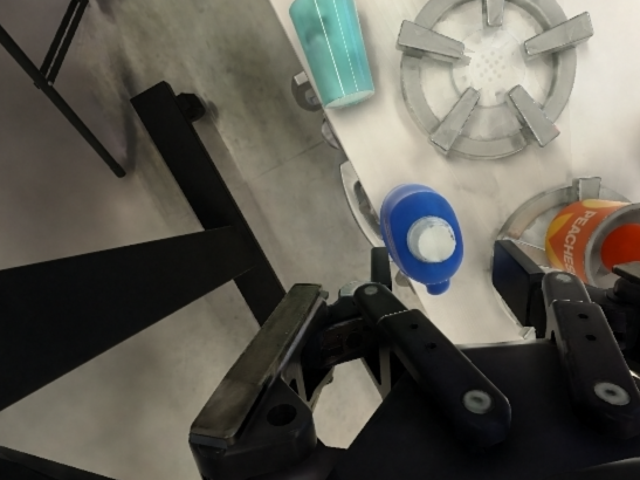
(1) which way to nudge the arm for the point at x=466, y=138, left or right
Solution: Right
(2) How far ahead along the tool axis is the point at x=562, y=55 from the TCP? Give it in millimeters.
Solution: 161 millimeters
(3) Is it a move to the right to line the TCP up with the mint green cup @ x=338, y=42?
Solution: No
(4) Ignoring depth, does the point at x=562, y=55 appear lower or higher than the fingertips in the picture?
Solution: Higher
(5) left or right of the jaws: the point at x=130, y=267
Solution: Left
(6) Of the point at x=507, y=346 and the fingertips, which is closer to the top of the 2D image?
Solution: The fingertips
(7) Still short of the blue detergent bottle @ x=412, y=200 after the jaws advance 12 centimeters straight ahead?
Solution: No
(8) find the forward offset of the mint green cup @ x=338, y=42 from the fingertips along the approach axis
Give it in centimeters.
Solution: 13.5 centimeters
